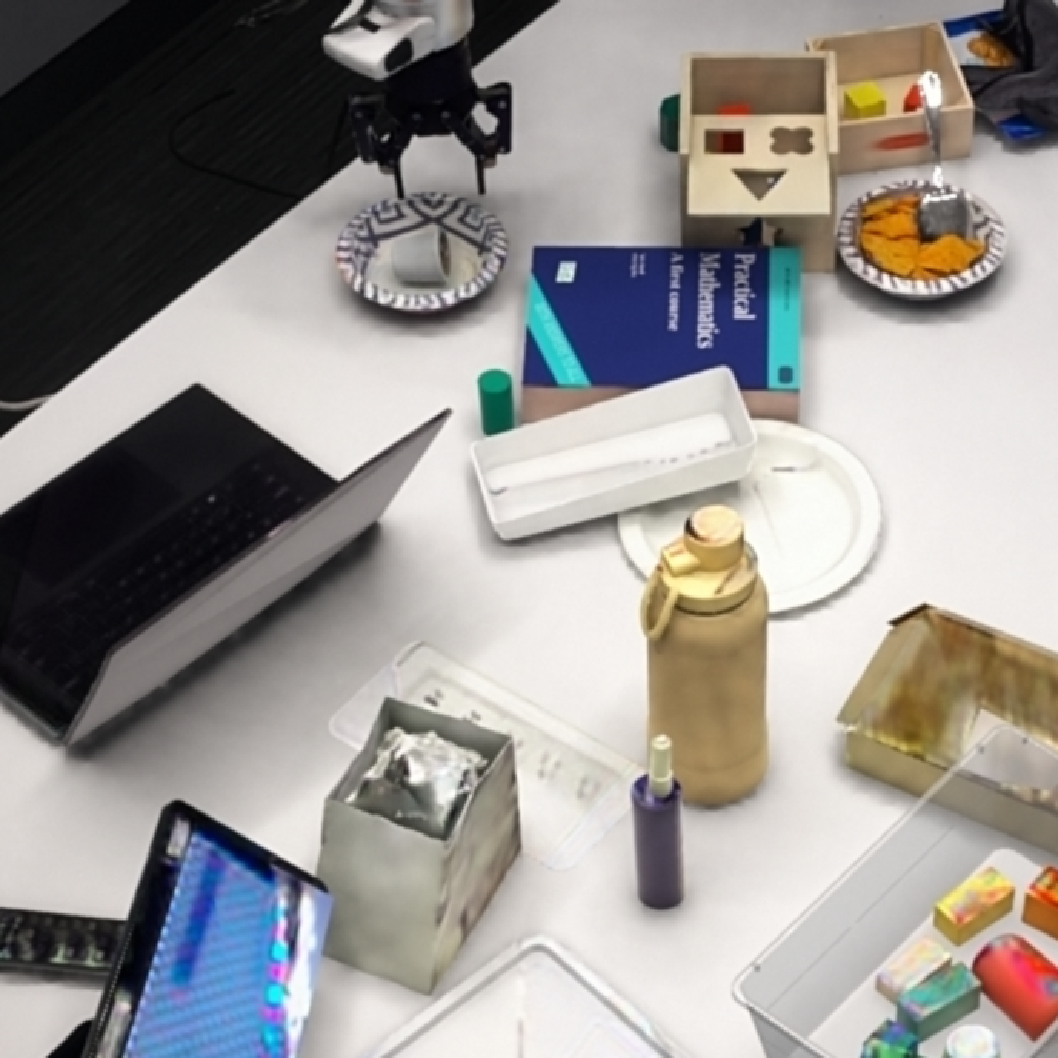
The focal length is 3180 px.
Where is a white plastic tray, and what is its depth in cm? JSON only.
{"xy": [632, 442], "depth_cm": 271.6}
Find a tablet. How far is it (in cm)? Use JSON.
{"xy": [208, 1024], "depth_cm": 220.8}
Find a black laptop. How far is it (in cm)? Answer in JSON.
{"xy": [206, 503], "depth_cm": 268.5}
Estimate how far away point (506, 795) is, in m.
2.393
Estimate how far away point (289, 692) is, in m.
2.570
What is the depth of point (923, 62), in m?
3.026
